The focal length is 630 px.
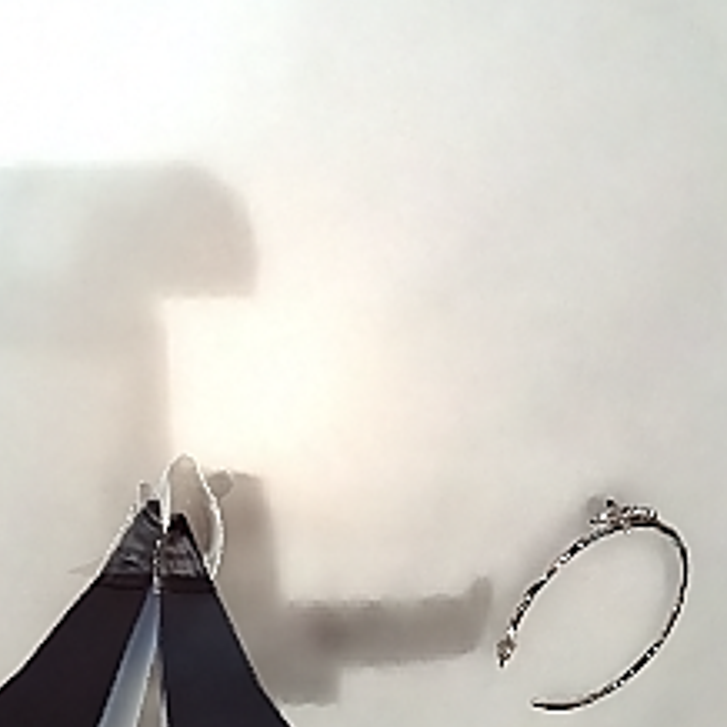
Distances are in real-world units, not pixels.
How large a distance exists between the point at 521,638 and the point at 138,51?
0.155 metres

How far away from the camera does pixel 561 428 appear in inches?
5.42

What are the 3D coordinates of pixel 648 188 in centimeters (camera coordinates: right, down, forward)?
(7.2, -4.0, 14.1)

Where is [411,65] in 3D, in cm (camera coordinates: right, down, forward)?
(1.3, -6.2, 12.4)

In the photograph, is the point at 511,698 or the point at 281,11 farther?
the point at 511,698

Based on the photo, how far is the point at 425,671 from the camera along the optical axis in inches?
5.28

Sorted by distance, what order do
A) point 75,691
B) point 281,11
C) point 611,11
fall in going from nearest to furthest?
point 75,691, point 281,11, point 611,11

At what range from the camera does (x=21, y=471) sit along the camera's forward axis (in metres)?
0.108

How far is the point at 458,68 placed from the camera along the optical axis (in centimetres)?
12.7

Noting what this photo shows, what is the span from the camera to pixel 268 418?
12.0 centimetres

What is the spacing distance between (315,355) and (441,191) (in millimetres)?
43

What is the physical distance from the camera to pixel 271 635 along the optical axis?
4.87 inches

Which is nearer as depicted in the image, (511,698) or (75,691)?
(75,691)

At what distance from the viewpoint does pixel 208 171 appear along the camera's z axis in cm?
11.4

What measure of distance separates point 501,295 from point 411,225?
0.024 metres

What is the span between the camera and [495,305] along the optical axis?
13.1 centimetres

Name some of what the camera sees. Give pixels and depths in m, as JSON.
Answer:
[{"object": "thin metallic hoop", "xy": [625, 525], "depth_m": 0.130}]

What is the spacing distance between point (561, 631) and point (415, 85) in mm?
130
